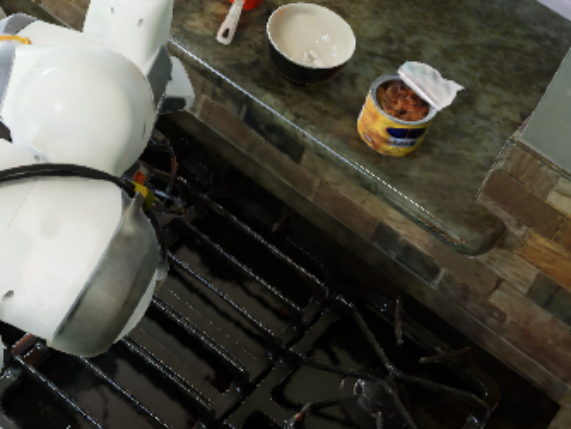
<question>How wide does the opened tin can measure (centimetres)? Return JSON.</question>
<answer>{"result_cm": 9}</answer>
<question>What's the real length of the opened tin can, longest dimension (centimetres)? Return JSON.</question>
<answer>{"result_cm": 13}</answer>
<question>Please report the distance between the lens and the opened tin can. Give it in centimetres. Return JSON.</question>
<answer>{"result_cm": 156}</answer>
